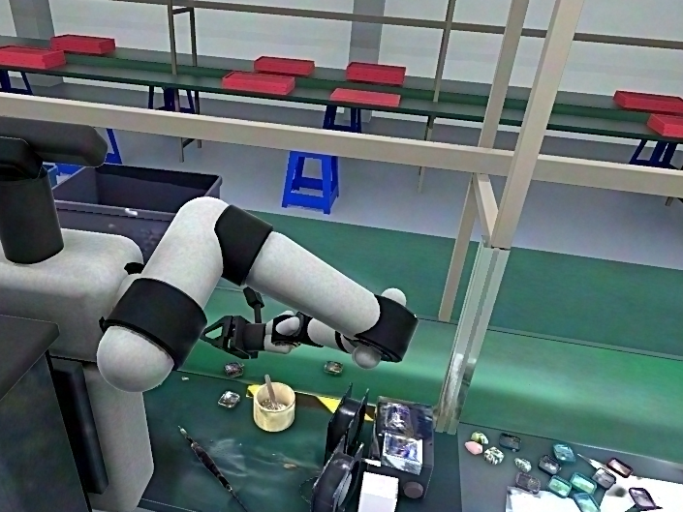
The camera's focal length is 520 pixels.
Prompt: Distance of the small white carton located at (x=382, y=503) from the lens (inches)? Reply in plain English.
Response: I'd say 34.8 inches.

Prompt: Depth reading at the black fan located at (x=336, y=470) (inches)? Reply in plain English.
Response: Roughly 33.6 inches.

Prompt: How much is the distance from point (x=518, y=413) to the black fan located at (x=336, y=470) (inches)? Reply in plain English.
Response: Just about 20.6 inches.

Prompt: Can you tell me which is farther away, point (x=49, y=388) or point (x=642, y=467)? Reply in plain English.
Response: Point (x=642, y=467) is farther.

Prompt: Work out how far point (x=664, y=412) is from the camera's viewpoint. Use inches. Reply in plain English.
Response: The depth is 48.5 inches.

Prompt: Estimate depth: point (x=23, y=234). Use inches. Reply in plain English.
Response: Depth: 20.4 inches.

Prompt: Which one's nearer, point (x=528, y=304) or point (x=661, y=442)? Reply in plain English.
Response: Point (x=661, y=442), I think.

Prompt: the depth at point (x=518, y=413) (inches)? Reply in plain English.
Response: 46.5 inches from the camera.

